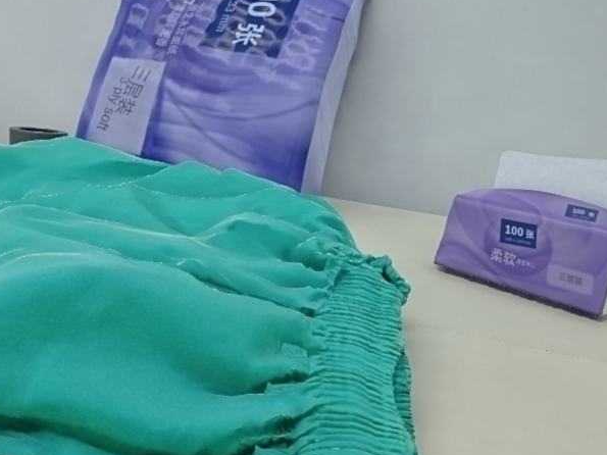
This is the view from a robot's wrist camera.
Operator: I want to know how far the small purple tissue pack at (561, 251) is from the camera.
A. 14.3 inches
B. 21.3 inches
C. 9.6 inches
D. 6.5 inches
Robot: A
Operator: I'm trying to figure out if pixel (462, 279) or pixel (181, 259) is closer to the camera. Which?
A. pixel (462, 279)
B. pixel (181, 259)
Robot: B
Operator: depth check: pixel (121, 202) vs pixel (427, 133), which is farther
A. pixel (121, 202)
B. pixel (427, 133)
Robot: B
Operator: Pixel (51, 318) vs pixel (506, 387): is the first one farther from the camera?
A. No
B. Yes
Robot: A
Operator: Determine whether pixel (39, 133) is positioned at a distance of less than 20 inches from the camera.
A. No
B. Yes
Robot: A
